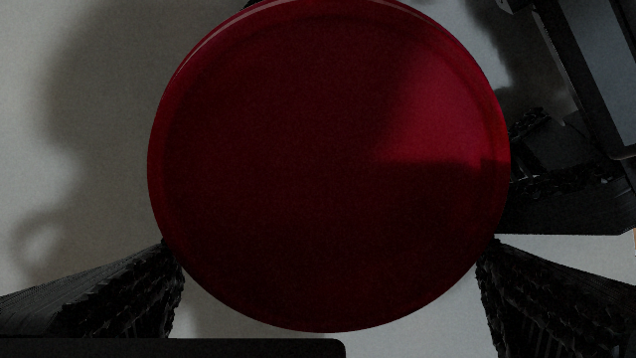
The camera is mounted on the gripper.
Distance from the fingertips to the surface at (15, 122): 150 mm.
The surface at (535, 221) lies at roughly 182 mm from the camera.
The forward distance from the fingertips along the tool axis to the surface at (78, 193) is 74 mm.
Measured in the wrist cam image, the surface at (535, 221)'s vertical distance from the end effector's aim line is 9 mm up.
Measured left/right from the fingertips, the surface at (535, 221) sits 64 mm right.
The TCP must translate sideways to align with the surface at (78, 193), by 108 mm left.
